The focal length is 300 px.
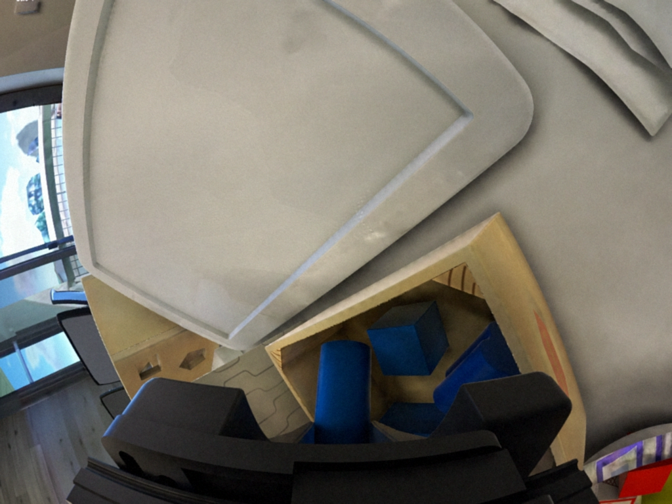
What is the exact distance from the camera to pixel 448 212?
140 mm

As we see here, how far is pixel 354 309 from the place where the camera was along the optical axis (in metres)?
0.111

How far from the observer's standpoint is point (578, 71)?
0.080 metres

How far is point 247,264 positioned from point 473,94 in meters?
0.161

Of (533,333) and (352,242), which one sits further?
(352,242)

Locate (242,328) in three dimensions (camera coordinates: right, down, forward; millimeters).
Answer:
(-84, 68, 254)

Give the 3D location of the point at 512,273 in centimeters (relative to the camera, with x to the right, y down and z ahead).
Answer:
(6.4, 0.8, 9.5)

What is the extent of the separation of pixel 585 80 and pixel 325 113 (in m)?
0.114

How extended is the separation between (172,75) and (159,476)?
0.139 metres

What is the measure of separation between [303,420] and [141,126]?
0.664ft

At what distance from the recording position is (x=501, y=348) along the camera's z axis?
4.50 inches

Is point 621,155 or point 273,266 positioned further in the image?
point 273,266

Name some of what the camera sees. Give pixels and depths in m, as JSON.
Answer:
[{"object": "blue cube", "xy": [417, 349], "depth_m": 0.133}, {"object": "blue cylinder", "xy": [338, 367], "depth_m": 0.145}]

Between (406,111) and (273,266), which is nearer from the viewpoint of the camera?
(406,111)

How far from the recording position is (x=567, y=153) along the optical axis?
0.096 metres

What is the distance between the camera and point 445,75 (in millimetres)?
87

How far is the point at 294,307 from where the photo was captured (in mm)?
211

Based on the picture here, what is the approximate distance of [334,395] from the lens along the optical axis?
13.7 cm
